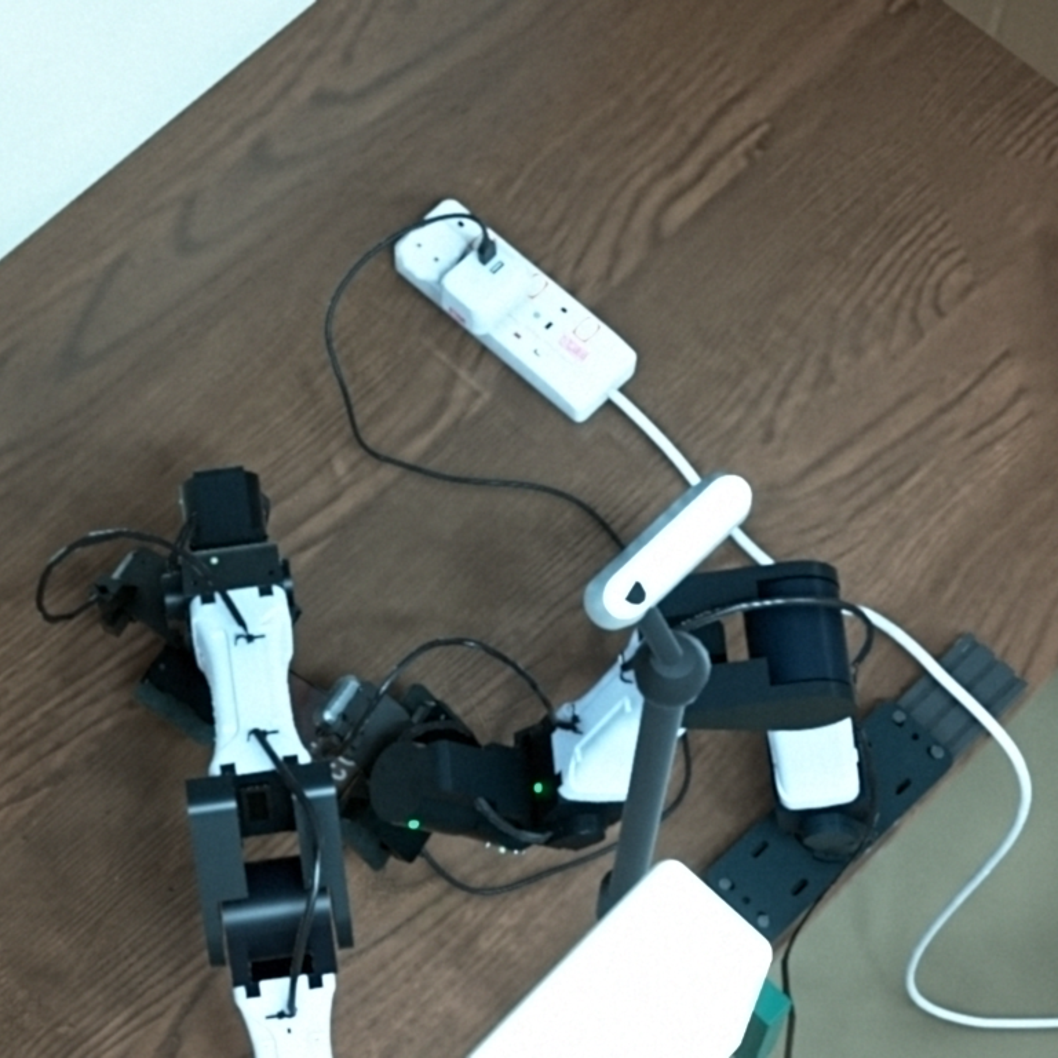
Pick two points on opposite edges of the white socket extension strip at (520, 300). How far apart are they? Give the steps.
Physical span ≈ 7.3 cm
Endpoints: (484, 344), (543, 274)
Apparent span = sqrt((543 - 484)^2 + (344 - 274)^2) = 92 px
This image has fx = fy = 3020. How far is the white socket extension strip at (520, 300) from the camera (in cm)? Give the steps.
Depth = focal length * physical span / apparent span = 3020 * 7.3 / 92 = 239.6 cm
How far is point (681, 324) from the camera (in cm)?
243.0
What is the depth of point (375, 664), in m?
2.31
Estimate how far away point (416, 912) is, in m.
2.23
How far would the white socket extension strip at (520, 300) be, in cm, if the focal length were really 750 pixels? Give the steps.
Depth = focal length * physical span / apparent span = 750 * 7.3 / 92 = 59.5 cm
